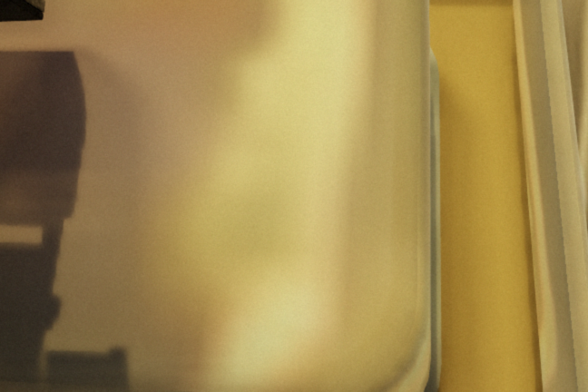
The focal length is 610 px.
[request] What would it take, sideways and vertically, for the arm to point at the point at [579, 68] (millimeters)?
[reply] In the wrist camera view, aligning the jaws with the point at [579, 68] takes a move of 157 millimetres right and 46 millimetres up.
[request] how far the point at [546, 257] from gripper fingers
I need it in millimeters.
[reply] The distance separating the point at [546, 257] from the fingertips is 142 millimetres.
[request] Measure how far the point at [513, 367] sits above or below the gripper's centerline in the wrist view. I need it in millimeters.
[reply] In the end effector frame, the vertical misalignment between the approach axis and the point at [513, 367] is 49 millimetres down.
